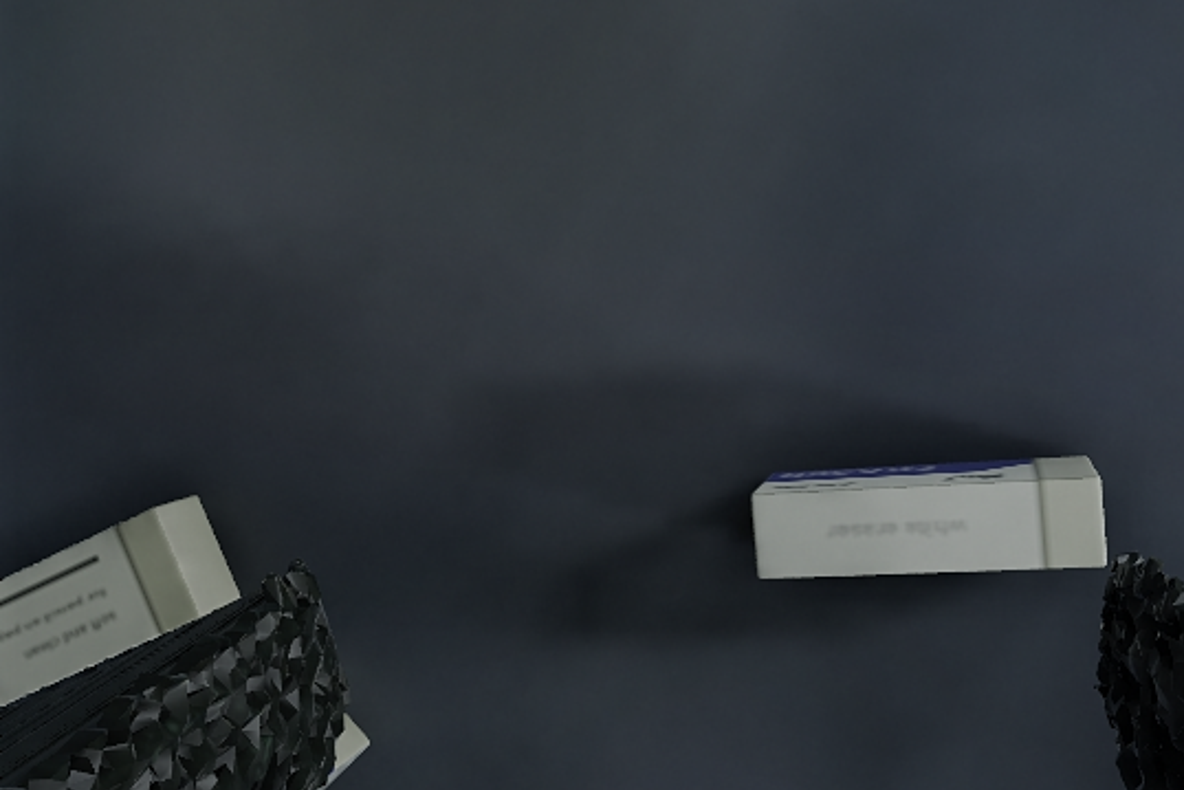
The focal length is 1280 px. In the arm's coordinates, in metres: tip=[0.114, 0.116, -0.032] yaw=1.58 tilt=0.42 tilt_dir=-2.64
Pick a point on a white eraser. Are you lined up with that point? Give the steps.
White eraser: at (1015, 498)
Where the gripper would land: (776, 553)
Error right in the picture: about 0.029 m
Error up in the picture: about 0.008 m
Picture right, in the arm's axes = (cos(yaw), sin(yaw)) = (cos(1.58), sin(1.58)) = (-0.009, 1.000)
Picture up, in the arm's axes = (-sin(yaw), cos(yaw)) = (-1.000, -0.009)
Move = error right * picture right + error up * picture up = 0.029 * (-0.009, 1.000) + 0.008 * (-1.000, -0.009) = (-0.008, 0.029) m
Target = tip + move = (0.114, 0.116) + (-0.008, 0.029) = (0.106, 0.145) m
Distance to move = sqrt((-0.008)^2 + 0.029^2) = 0.030 m
Lined up (within 0.02 m)? 0.030 >= 0.02, so no
